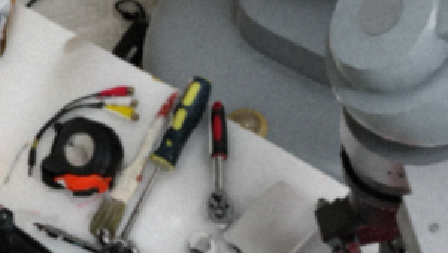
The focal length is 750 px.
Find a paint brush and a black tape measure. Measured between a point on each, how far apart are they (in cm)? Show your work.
Paint brush: at (120, 193), depth ≈ 80.9 cm
Black tape measure: at (96, 150), depth ≈ 79.9 cm
Gap across the image ≈ 5.2 cm
Depth gap = 80.9 - 79.9 = 1.0 cm
Distance = √(gap across the image² + depth gap²) = √(5.2² + 1.0²) = 5.3 cm
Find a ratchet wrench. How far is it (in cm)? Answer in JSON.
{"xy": [226, 214], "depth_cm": 77.0}
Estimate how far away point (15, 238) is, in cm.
67.9
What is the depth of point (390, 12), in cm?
34.1
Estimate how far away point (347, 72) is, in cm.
36.1
